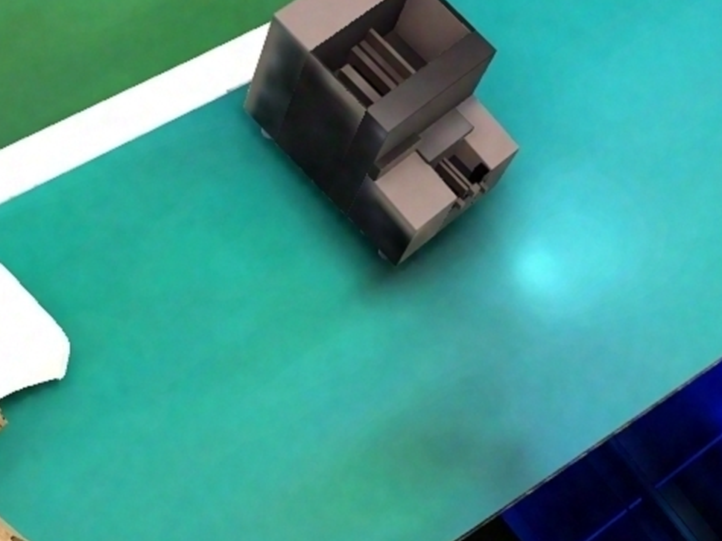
Comparing how far the surface at (546, 535) and the screw feeder at (403, 91) are from the camera, the nearer is the screw feeder at (403, 91).
The surface at (452, 14) is at a depth of 1.21 m.
Measured from the camera, the surface at (353, 22) is 1.19 m away.
The depth of the surface at (292, 155) is 1.27 m.
